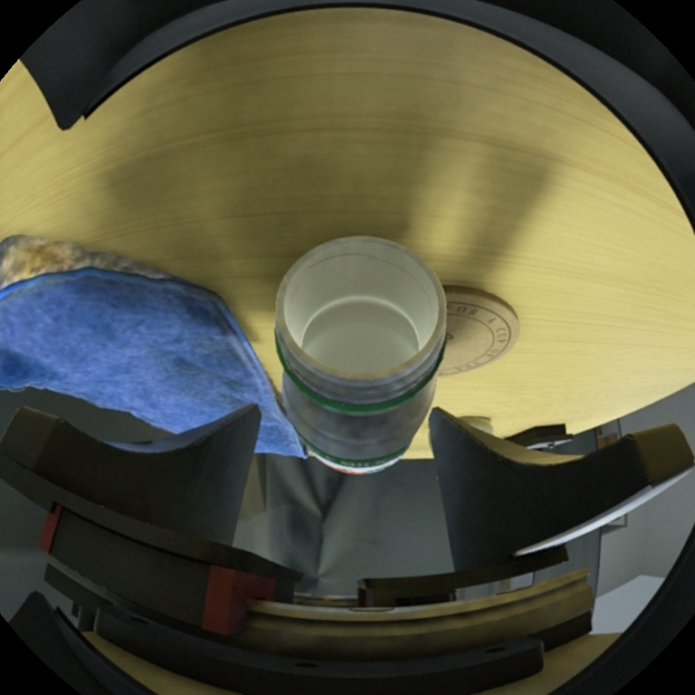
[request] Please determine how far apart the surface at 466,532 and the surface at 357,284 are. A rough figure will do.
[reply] approx. 9 centimeters
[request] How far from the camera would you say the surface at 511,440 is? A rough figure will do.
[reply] approx. 47 centimeters
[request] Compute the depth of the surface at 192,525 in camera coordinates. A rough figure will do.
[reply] approx. 8 centimeters
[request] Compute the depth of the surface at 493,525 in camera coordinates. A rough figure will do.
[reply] approx. 7 centimeters
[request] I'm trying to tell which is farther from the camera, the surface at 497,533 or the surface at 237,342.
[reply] the surface at 237,342
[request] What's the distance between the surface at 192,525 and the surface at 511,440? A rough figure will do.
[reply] approx. 53 centimeters
